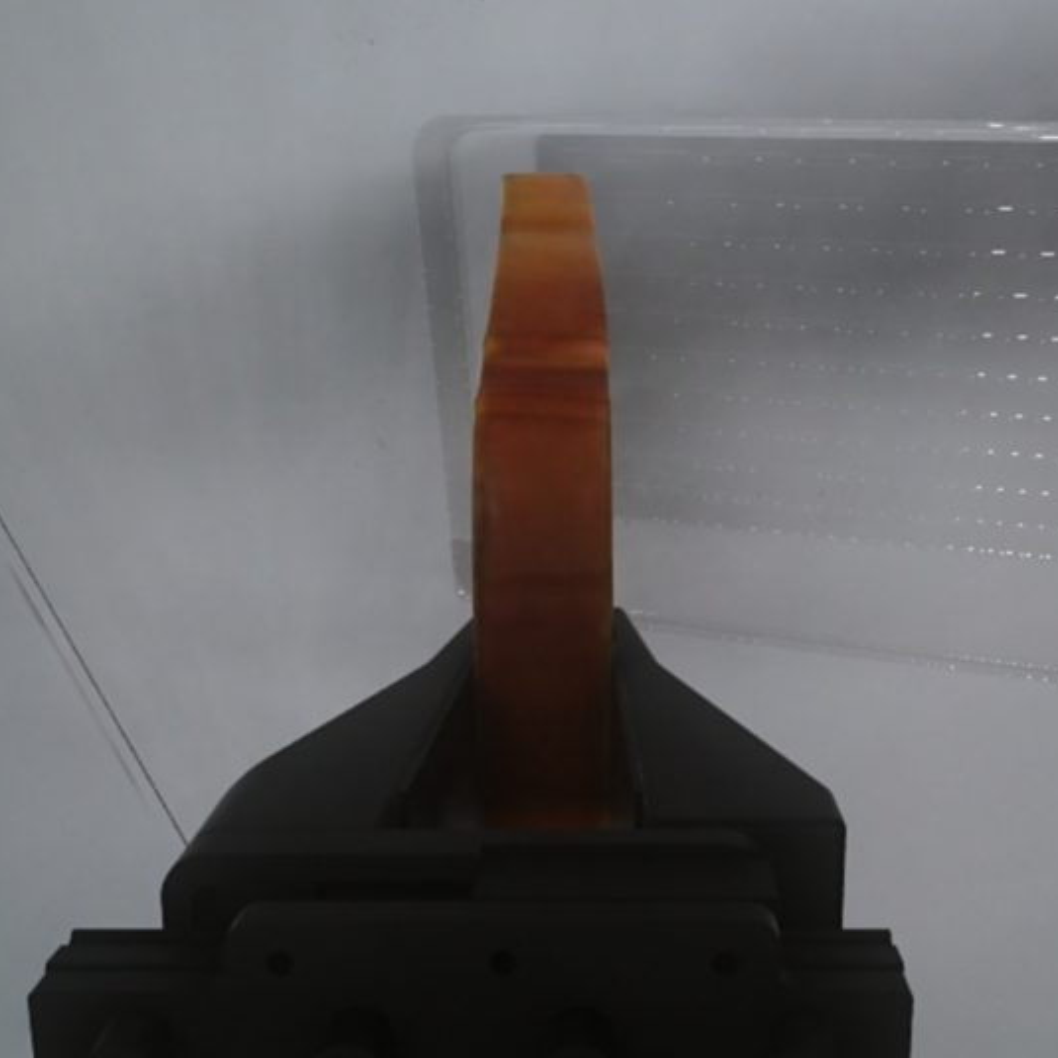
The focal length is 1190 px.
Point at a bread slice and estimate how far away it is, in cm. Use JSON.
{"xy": [525, 372], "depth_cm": 18.1}
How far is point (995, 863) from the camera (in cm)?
38.9
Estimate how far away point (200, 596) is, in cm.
43.5
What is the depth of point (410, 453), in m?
0.38
